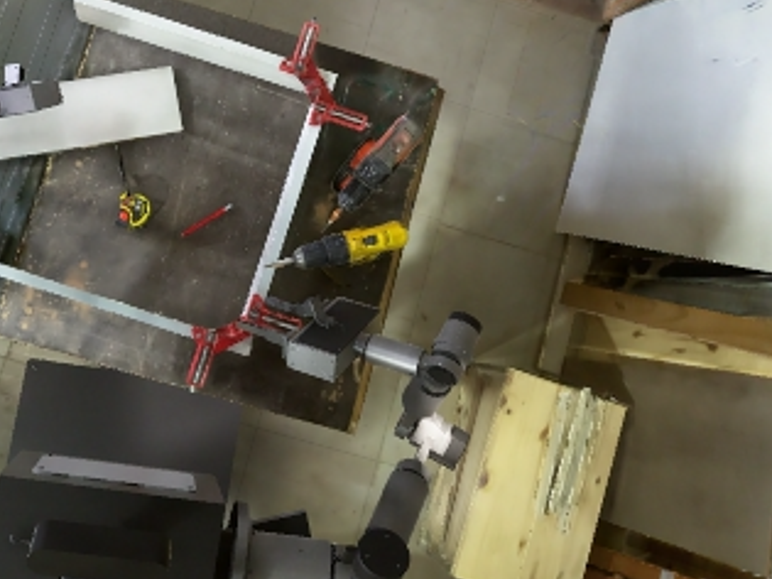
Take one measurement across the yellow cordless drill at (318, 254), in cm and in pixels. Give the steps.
Actual span ≈ 24.1 cm
Edges: (265, 267), (406, 234)
Apparent span = √((406 - 265)² + (267 - 234)²) = 145 px
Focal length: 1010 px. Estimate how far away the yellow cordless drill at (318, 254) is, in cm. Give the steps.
Distance = focal length × actual span / apparent span = 1010 × 24.1 / 145 = 167.9 cm
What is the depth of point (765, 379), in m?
2.203
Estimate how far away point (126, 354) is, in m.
1.781
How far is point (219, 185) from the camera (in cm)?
185.0
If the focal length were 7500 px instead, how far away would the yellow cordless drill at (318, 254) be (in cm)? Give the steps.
Distance = focal length × actual span / apparent span = 7500 × 24.1 / 145 = 1246.6 cm
